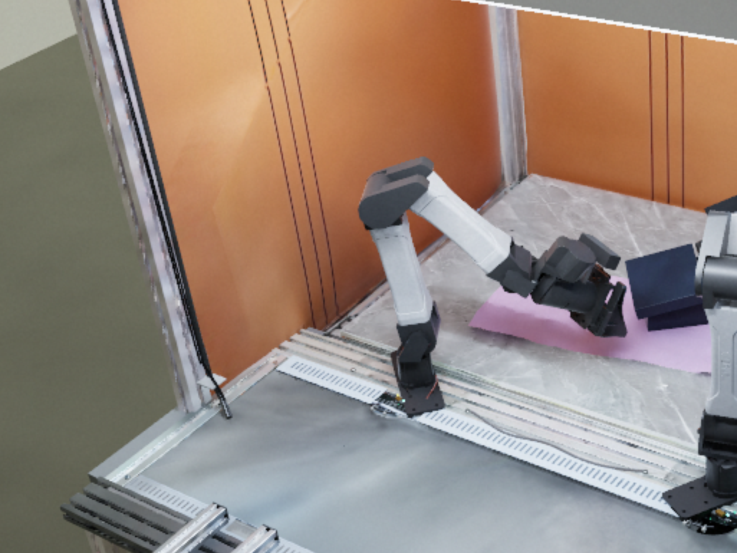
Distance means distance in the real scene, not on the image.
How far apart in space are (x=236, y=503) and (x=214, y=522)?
84 millimetres

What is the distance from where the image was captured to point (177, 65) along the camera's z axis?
2.259m

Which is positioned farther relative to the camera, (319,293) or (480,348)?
(319,293)

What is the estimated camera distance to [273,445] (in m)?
2.351

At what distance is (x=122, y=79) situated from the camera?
84.45 inches

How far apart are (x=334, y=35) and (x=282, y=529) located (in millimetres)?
912

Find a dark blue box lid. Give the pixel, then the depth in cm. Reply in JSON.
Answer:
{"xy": [652, 285], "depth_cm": 244.8}

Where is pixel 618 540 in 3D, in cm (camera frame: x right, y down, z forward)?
(37.8, 40.0, 202.7)

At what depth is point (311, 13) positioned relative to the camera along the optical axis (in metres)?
2.459

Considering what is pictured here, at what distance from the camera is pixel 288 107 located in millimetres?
2474

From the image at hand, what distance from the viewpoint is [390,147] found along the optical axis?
8.867ft

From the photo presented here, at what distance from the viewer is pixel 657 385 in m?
2.333

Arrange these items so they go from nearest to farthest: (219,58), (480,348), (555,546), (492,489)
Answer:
(555,546) < (492,489) < (219,58) < (480,348)

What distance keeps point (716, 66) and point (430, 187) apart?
0.798m

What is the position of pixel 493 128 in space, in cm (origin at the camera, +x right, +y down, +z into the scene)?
(27.2, -32.2, 297.2)

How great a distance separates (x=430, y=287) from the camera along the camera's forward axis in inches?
106.70

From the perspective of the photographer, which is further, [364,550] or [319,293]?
[319,293]

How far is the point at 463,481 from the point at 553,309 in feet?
1.666
